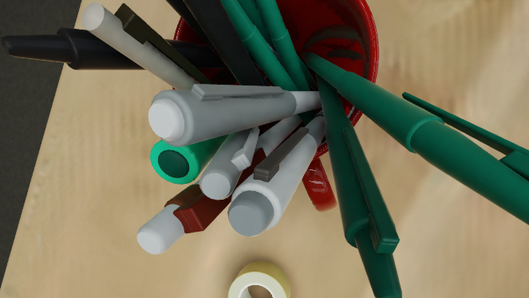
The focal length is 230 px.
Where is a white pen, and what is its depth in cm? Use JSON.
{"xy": [124, 27], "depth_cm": 6.3}
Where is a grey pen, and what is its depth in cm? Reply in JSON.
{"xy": [167, 110], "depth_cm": 4.1}
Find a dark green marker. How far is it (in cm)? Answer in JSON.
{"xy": [376, 250], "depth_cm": 3.7}
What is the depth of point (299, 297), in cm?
18.3
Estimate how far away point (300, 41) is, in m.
0.150
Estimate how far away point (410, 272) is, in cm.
16.8
